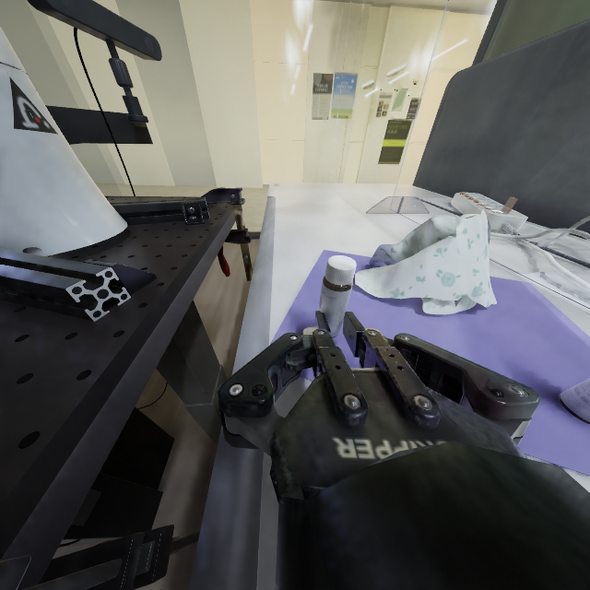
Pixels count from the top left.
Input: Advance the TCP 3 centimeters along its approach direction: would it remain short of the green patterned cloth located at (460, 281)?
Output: Yes
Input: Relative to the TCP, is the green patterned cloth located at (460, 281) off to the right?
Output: Yes
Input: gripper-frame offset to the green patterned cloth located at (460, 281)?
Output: Right 15.0 centimeters, then up 2.3 centimeters, then forward 5.2 centimeters
